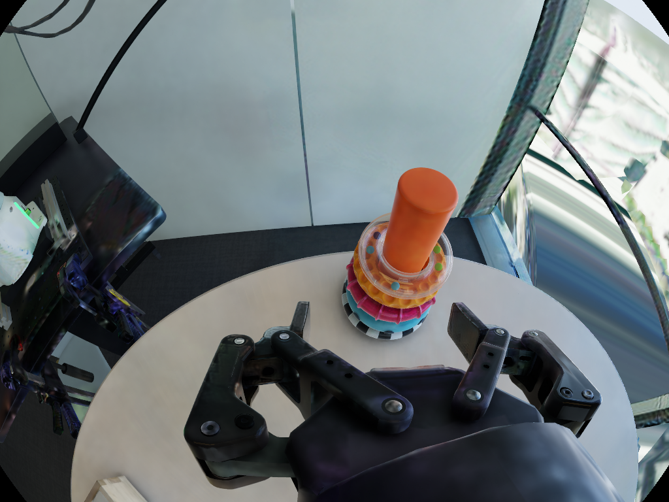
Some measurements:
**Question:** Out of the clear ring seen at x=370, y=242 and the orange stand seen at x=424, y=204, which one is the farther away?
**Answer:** clear ring

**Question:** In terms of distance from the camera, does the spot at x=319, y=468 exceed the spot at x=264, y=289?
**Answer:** No

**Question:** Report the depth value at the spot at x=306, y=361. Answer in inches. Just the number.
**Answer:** 3.5

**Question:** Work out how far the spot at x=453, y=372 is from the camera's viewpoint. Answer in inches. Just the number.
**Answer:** 3.5

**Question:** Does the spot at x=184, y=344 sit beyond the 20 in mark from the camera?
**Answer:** No

